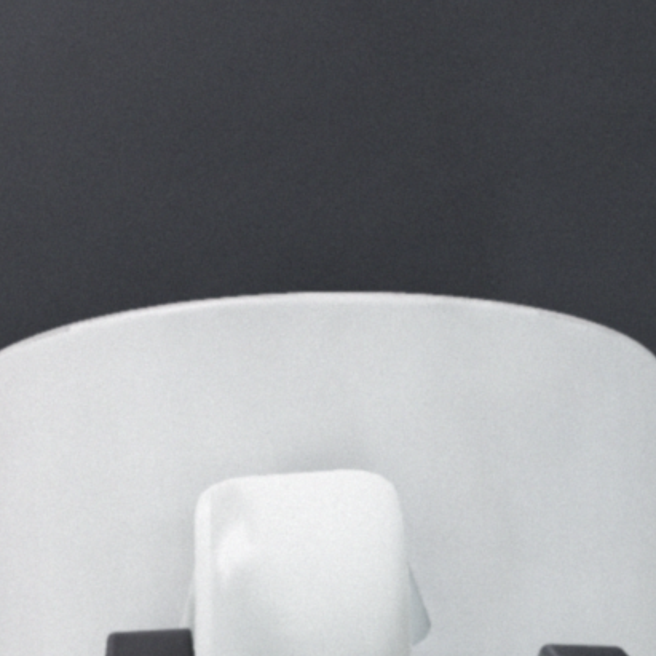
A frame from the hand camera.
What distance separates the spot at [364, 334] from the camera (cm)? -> 19.5 cm
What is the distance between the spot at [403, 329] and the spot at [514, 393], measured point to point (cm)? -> 1.3 cm
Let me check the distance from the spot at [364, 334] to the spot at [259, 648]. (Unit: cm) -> 5.2 cm
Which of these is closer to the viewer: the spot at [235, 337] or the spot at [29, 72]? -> The spot at [235, 337]
